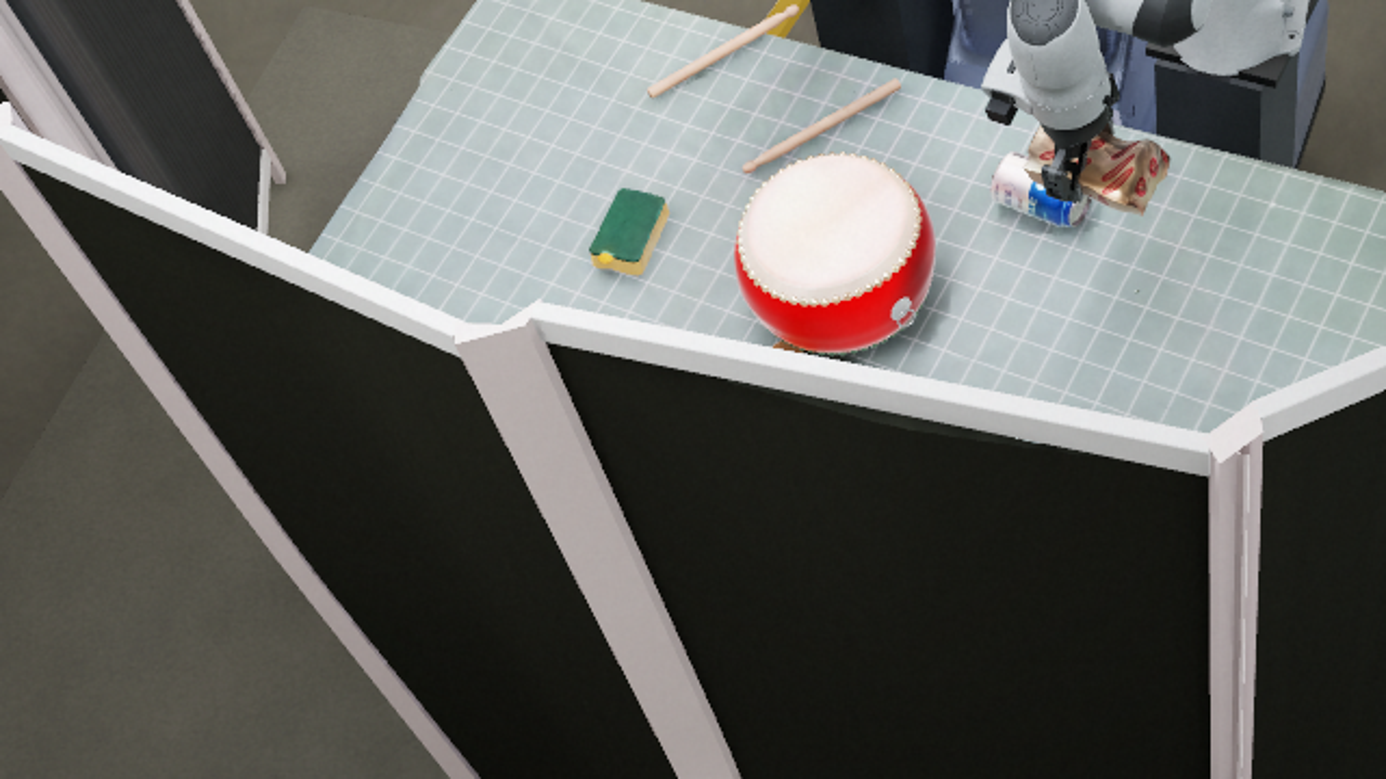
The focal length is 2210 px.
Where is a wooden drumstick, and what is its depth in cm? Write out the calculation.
Location: (858, 107)
Opposite edges: (743, 170), (900, 82)
Apparent span = sqrt((900 - 743)^2 + (170 - 82)^2) = 180 px
Real span: about 23.5 cm
Depth = focal length * real span / apparent span = 2210 * 23.5 / 180 = 288.5 cm
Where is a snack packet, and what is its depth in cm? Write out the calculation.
Location: (1120, 176)
Opposite edges: (1112, 209), (1135, 140)
Apparent span = sqrt((1135 - 1112)^2 + (209 - 140)^2) = 73 px
Real span: about 8.3 cm
Depth = focal length * real span / apparent span = 2210 * 8.3 / 73 = 251.3 cm
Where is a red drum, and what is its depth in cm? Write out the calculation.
Location: (873, 256)
Opposite edges: (734, 253), (935, 253)
Apparent span = 935 - 734 = 201 px
Real span: about 23.6 cm
Depth = focal length * real span / apparent span = 2210 * 23.6 / 201 = 259.5 cm
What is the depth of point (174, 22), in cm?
354.3
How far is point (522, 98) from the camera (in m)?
2.980
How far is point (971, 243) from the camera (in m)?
2.707
